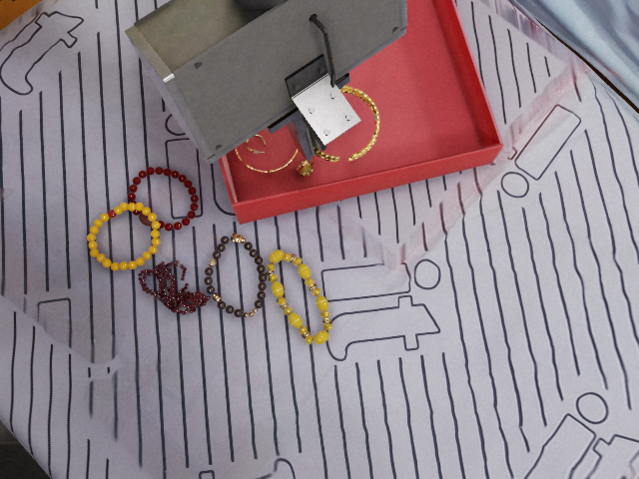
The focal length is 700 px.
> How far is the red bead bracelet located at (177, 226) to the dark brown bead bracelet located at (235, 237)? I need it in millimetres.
54
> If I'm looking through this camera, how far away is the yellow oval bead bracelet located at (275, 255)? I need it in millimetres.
624
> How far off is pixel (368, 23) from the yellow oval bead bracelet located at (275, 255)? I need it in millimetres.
263
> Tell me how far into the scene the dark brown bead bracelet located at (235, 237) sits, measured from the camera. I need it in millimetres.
630
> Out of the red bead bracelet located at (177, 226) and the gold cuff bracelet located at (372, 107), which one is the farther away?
red bead bracelet
